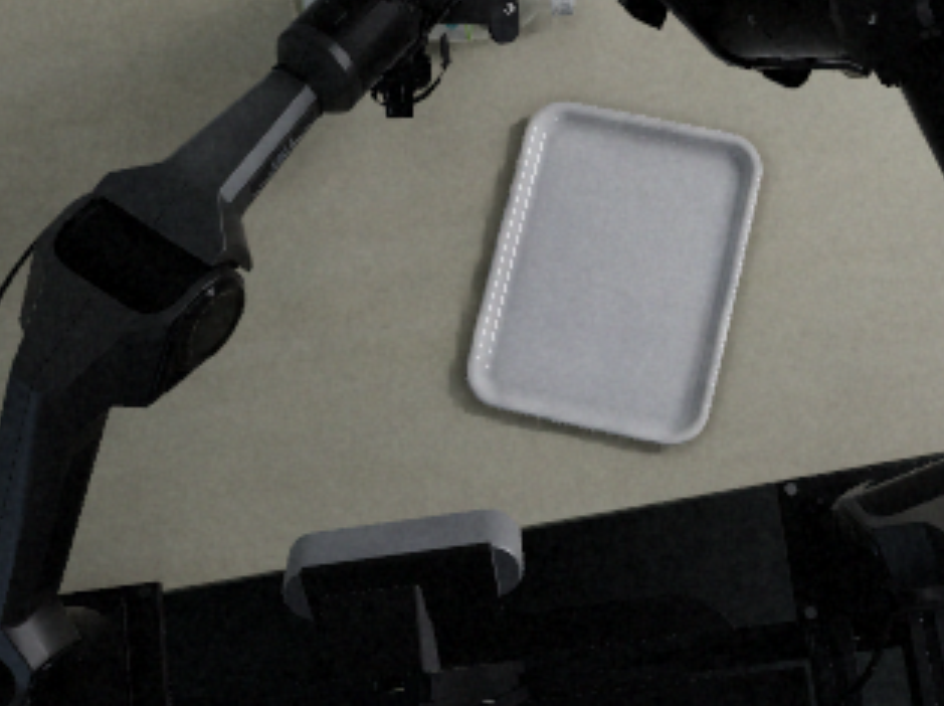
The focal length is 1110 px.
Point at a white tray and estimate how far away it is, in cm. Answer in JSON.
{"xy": [649, 233], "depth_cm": 90.5}
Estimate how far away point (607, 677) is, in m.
0.871
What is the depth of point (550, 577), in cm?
161.7
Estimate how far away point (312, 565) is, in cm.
40.3
